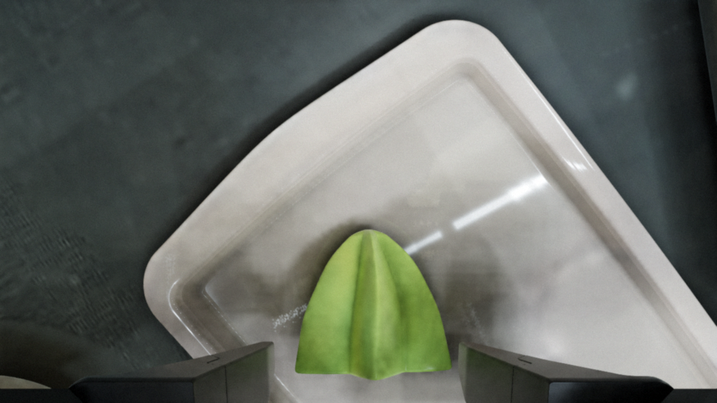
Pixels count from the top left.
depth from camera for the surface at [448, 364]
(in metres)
about 0.195 meters
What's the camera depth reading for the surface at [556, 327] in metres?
about 0.228 meters
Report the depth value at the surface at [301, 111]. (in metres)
about 0.199 meters
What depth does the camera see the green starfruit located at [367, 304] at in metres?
about 0.189 meters
